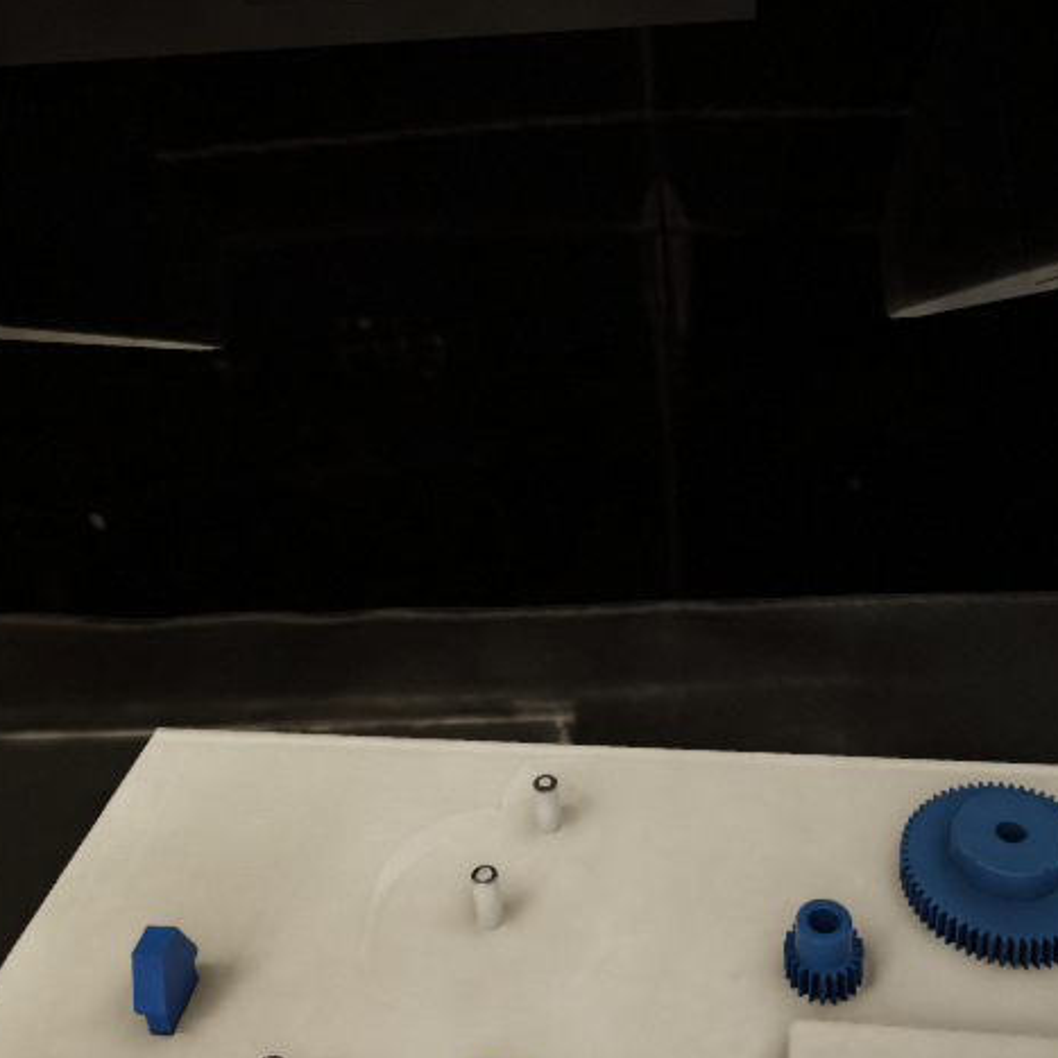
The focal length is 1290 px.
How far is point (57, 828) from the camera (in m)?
0.441
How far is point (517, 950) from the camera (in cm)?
37.6
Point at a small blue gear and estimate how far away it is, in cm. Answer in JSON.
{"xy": [828, 959], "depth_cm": 34.9}
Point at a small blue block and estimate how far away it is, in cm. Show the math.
Location: (168, 950)
Endpoints: (165, 927), (165, 1035)
Size in pixels = 1035 - 927 = 108 px
Actual size: about 3.0 cm
Distance from the camera = focal length * actual size / size in pixels = 1290 * 3.0 / 108 = 35.8 cm
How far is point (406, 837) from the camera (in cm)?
41.8
